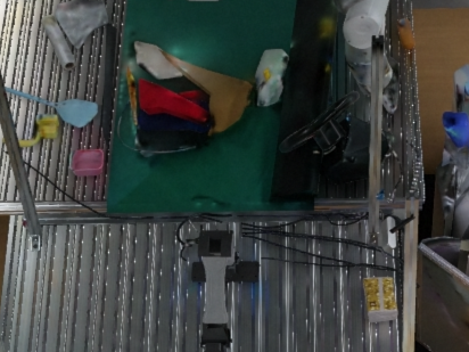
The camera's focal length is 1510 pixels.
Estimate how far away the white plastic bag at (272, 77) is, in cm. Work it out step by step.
Real size ≈ 9.2 cm
Edge pixels: (256, 72), (282, 81)
Apparent size = √((282 − 256)² + (81 − 72)²) = 28 px
Depth = focal length × real size ÷ apparent size = 1510 × 9.2 ÷ 28 = 496.1 cm
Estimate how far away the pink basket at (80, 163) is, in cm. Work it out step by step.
Real size ≈ 10.6 cm
Edge pixels: (69, 162), (103, 162)
Apparent size = 103 − 69 = 34 px
Depth = focal length × real size ÷ apparent size = 1510 × 10.6 ÷ 34 = 470.8 cm
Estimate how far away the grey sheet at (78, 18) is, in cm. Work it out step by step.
Real size ≈ 16.9 cm
Edge pixels: (62, 29), (104, 4)
Apparent size = √((104 − 62)² + (29 − 4)²) = 49 px
Depth = focal length × real size ÷ apparent size = 1510 × 16.9 ÷ 49 = 520.8 cm
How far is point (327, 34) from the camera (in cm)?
499.0
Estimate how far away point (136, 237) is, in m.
4.556
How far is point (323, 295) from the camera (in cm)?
443.8
